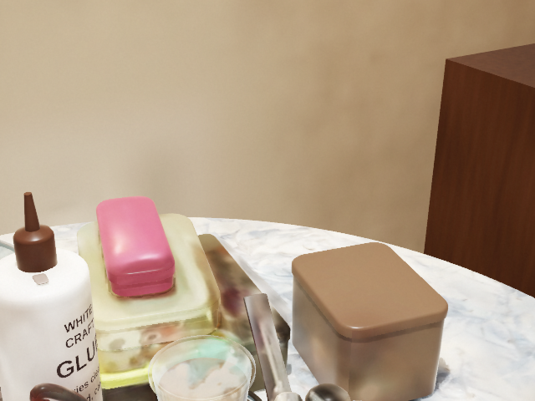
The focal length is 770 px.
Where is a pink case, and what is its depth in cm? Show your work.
Location: (136, 220)
Edges: (102, 251), (167, 239)
Size in the image = √((167 − 102)² + (251 − 239)²) = 66 px
Physical size ≈ 6.8 cm
Depth = focal length × physical size / size in the image = 770 × 6.8 / 66 = 79.3 cm
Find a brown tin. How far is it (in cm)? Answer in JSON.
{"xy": [342, 291], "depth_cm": 78.8}
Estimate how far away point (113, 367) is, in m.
0.738
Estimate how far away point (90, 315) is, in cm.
62.7
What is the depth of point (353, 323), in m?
0.738
